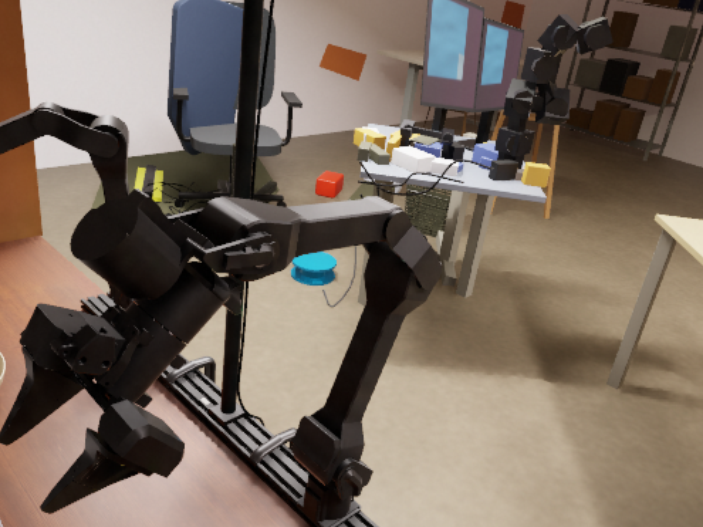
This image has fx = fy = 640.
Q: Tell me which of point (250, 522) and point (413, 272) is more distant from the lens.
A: point (250, 522)
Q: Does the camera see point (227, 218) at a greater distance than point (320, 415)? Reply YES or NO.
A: NO
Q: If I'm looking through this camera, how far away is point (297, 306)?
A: 112.6 inches
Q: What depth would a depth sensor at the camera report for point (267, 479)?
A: 36.0 inches
